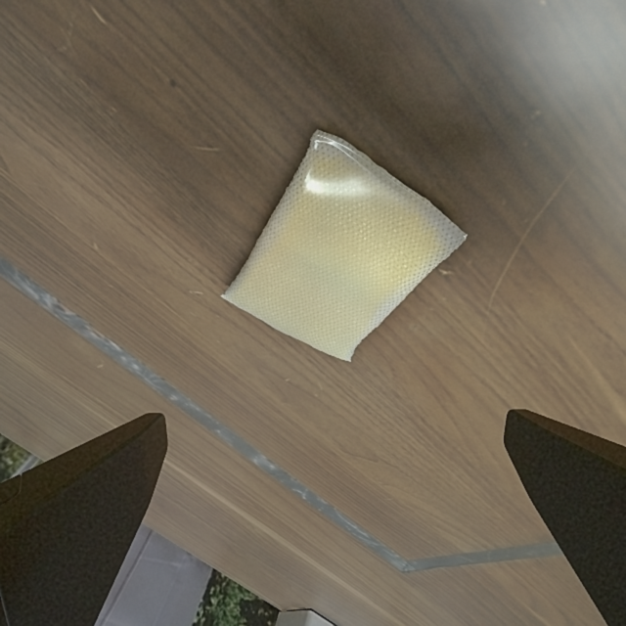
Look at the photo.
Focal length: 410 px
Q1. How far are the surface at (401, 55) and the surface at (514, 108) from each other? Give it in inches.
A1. 1.8 inches

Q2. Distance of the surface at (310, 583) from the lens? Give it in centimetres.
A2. 48.1 centimetres

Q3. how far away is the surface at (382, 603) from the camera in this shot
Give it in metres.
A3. 0.460 metres

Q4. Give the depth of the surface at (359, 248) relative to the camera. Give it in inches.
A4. 7.4 inches

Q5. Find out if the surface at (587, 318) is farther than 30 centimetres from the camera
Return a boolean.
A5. false

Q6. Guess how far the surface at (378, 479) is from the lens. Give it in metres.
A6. 0.318 metres

